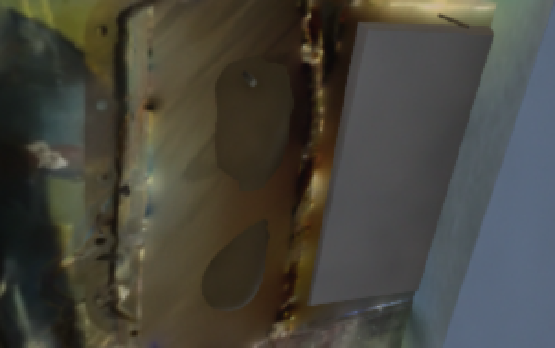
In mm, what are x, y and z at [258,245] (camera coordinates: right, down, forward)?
(-16, 59, 612)

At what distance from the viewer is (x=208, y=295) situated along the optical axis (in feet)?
2.016

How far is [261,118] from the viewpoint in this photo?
0.543 meters

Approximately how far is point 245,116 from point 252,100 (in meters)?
0.013

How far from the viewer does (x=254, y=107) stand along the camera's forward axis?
21.25 inches

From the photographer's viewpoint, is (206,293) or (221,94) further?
(206,293)

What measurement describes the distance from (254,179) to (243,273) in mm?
82

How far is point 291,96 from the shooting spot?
1.853ft

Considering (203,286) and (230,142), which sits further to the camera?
(203,286)

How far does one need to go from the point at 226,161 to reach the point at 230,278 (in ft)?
0.349

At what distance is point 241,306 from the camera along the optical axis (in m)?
0.638

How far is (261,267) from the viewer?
0.626 m

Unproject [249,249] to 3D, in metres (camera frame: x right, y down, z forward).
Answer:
(-0.023, 0.062, 0.606)

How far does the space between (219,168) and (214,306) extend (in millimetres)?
132

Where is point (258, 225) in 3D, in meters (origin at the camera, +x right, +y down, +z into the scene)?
(-0.016, 0.042, 0.606)

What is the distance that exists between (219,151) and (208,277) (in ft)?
0.372

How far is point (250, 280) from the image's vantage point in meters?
0.616

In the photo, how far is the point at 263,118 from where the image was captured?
54.4 centimetres

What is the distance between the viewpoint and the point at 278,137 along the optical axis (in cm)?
56.4
